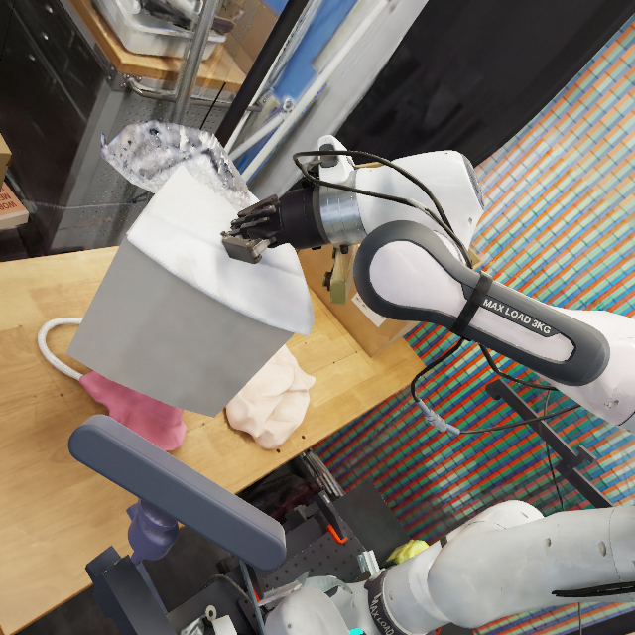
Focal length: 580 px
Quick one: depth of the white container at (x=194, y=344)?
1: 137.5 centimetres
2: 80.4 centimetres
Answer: 2
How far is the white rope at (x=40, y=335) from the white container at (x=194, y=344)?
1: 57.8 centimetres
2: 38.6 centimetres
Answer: 2
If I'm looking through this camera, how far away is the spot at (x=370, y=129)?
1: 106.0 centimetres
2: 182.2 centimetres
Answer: 2
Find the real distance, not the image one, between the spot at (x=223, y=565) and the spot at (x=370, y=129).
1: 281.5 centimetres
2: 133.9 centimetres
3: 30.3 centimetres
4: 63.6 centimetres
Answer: 2
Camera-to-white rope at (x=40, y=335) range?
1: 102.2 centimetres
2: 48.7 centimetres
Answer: 1
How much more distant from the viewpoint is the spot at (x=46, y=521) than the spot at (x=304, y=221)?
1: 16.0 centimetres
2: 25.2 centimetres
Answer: 1
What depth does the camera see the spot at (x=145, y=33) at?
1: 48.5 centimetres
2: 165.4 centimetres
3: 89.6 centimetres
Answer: 2
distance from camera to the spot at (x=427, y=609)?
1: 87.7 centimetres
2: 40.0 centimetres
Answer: 1
